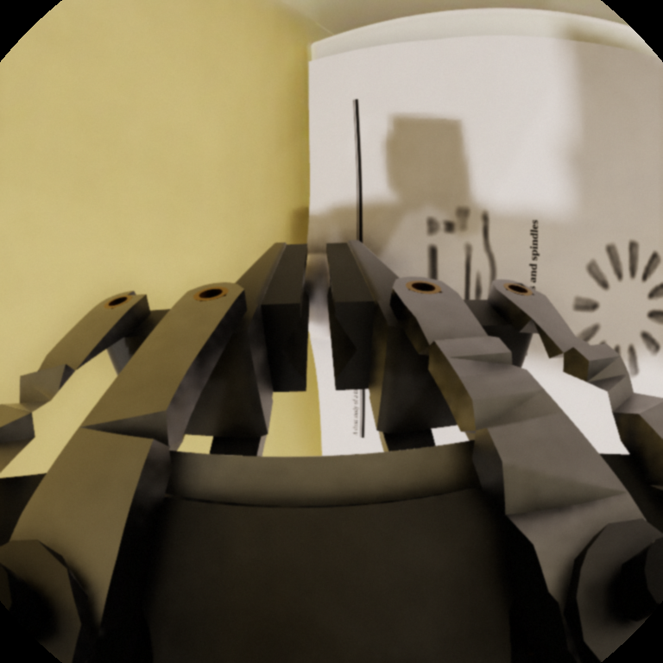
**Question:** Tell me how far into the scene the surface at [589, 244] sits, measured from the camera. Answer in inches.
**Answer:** 2.8 in, roughly.

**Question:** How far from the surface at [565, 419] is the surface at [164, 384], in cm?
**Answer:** Estimated: 3.7 cm.

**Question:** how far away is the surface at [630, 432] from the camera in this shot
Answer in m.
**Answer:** Close to 0.018 m.

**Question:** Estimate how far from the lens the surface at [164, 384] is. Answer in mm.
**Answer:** 25 mm.

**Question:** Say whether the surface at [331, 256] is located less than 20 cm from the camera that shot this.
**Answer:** yep

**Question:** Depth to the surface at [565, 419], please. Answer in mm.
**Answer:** Somewhere near 19 mm.

